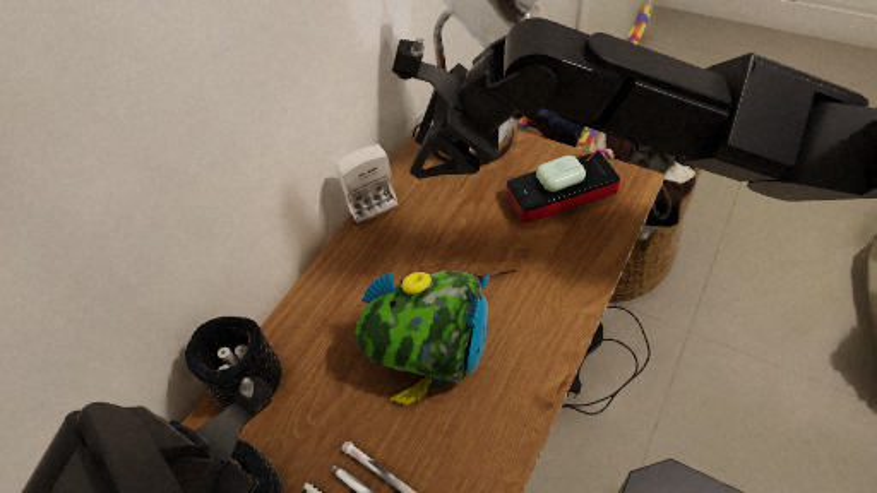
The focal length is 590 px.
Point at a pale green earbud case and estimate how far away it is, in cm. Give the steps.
Location: (562, 177)
Opposite edges: (539, 181), (583, 165)
Size in pixels = √((583 - 539)² + (181 - 165)²) = 47 px
Physical size ≈ 6.5 cm
Depth = focal length · physical size / size in pixels = 590 · 6.5 / 47 = 81.6 cm
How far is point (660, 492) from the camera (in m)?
1.130
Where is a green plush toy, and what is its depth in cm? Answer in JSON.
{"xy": [405, 324], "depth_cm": 63.2}
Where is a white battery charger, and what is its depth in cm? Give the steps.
Location: (374, 190)
Opposite edges: (344, 190), (392, 176)
Size in pixels = √((392 - 344)² + (190 - 176)²) = 50 px
Physical size ≈ 7.0 cm
Depth = focal length · physical size / size in pixels = 590 · 7.0 / 50 = 82.6 cm
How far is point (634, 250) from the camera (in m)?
1.477
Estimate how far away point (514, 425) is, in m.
0.662
